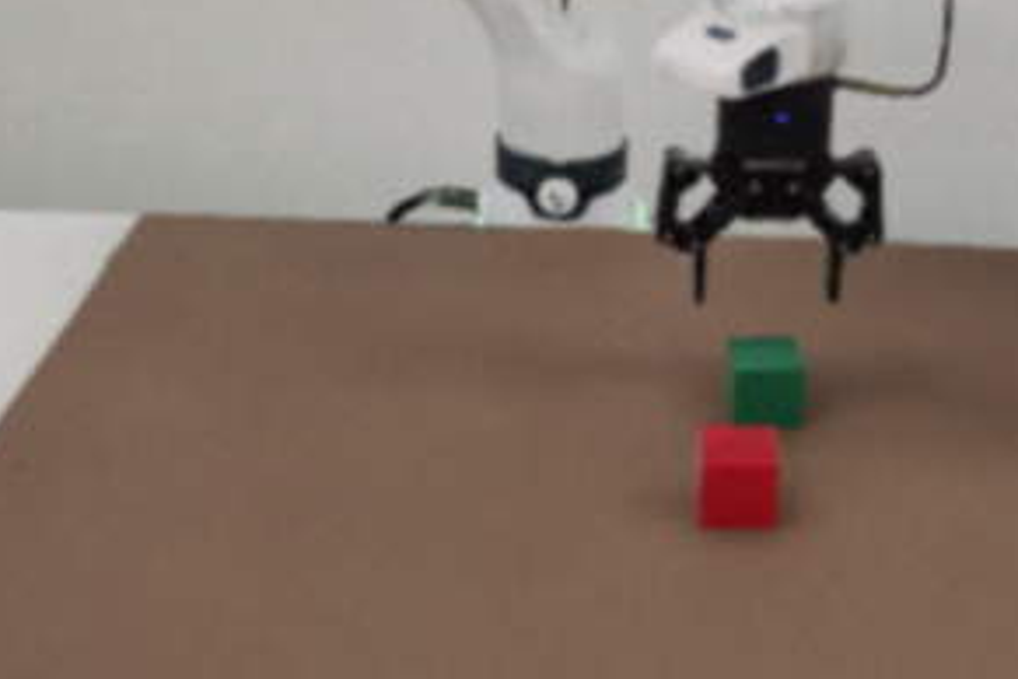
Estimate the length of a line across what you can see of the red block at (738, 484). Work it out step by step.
Real size ≈ 6.3 cm
Edges: (738, 427), (738, 527)
Size in pixels = 527 − 427 = 100 px
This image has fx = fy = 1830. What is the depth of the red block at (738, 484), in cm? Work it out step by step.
Depth = focal length × real size ÷ size in pixels = 1830 × 6.3 ÷ 100 = 115.3 cm
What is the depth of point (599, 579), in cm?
110.0
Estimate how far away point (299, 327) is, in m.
1.37
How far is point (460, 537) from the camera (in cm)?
113.3
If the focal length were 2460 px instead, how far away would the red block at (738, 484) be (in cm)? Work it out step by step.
Depth = focal length × real size ÷ size in pixels = 2460 × 6.3 ÷ 100 = 155.0 cm
